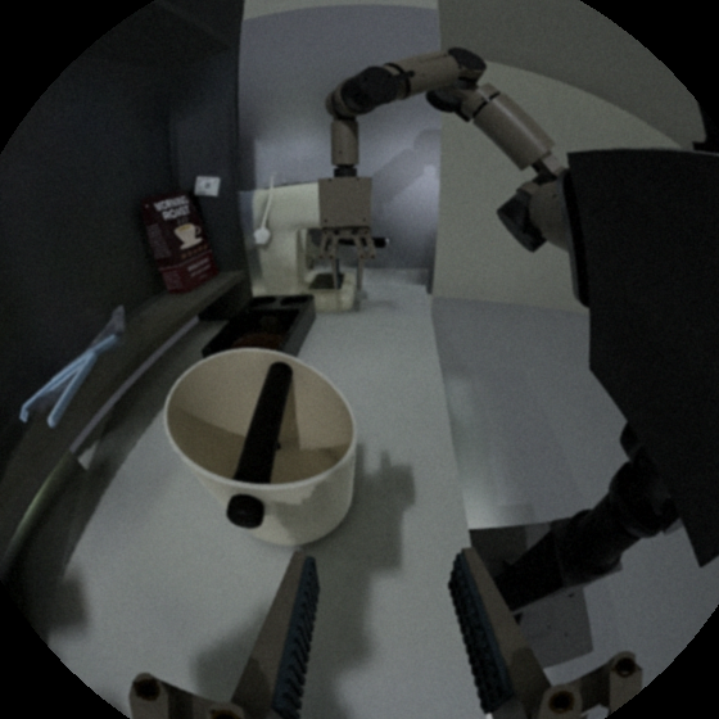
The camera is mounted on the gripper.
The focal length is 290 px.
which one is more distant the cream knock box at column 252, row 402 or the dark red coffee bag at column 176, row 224 The dark red coffee bag
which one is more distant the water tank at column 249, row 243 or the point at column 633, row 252 The water tank at column 249, row 243
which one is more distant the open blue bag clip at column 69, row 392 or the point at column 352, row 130 The point at column 352, row 130
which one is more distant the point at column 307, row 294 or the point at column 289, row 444 The point at column 307, row 294
